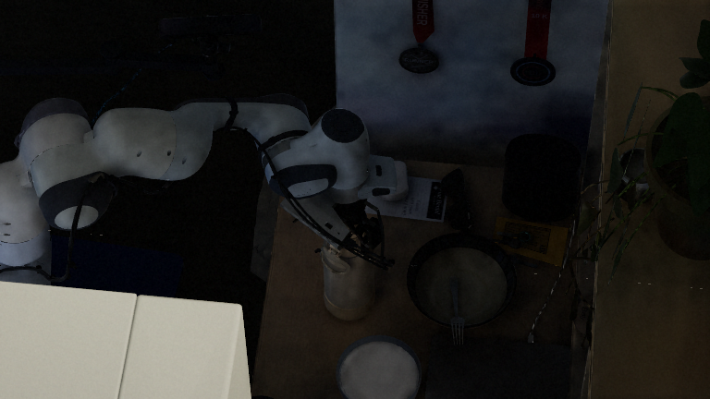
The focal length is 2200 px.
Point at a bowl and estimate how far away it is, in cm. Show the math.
Position in the image: (496, 290)
Edges: (406, 281), (516, 281)
Size in pixels = 516 − 406 = 110 px
True size ≈ 20.1 cm
Depth = focal length × true size ÷ size in pixels = 2200 × 20.1 ÷ 110 = 402.0 cm
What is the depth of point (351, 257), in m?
3.868
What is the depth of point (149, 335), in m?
1.907
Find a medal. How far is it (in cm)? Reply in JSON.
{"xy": [520, 72], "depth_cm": 409.1}
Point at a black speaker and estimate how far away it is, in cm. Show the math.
Position in the image: (529, 160)
Edges: (504, 173), (578, 182)
Size in pixels = √((578 − 504)² + (182 − 173)²) = 75 px
True size ≈ 13.8 cm
Depth = focal length × true size ÷ size in pixels = 2200 × 13.8 ÷ 75 = 404.8 cm
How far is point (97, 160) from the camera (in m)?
3.404
